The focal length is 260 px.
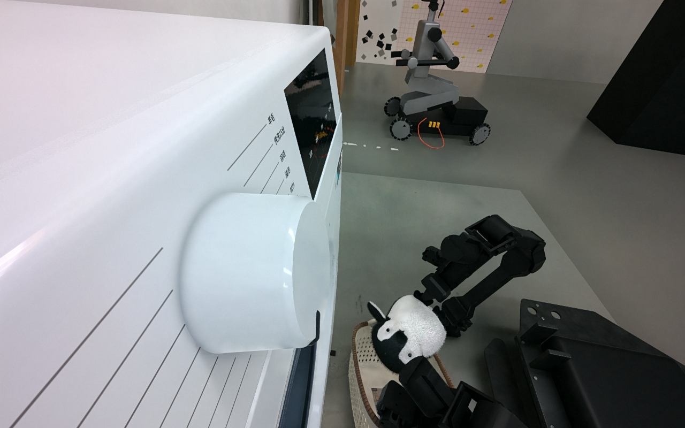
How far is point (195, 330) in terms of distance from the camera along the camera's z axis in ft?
0.229

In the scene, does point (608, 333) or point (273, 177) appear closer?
point (273, 177)

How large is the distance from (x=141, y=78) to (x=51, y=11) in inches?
10.99

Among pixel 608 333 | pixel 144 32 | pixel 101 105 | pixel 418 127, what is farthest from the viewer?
pixel 418 127

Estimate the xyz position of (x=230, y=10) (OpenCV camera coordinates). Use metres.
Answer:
(-0.447, -0.813, 1.050)

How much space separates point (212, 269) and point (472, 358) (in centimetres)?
101.7

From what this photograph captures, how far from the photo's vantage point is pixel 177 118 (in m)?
0.077

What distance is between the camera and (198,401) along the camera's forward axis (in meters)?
0.073

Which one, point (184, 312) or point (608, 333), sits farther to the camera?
point (608, 333)

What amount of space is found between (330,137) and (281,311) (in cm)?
22.9

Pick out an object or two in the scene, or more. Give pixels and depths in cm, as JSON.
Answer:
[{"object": "washer knob", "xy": [252, 230], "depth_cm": 7.1}]

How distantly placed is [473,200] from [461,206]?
113 millimetres

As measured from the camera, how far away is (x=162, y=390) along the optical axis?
6.1 centimetres

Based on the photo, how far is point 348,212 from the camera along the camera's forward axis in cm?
138.1

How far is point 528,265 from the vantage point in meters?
0.713

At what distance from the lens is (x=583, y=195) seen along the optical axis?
5.382 feet

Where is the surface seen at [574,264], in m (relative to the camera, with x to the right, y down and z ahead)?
(1.058, 0.228, 1.196)

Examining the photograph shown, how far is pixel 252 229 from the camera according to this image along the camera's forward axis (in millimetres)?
71
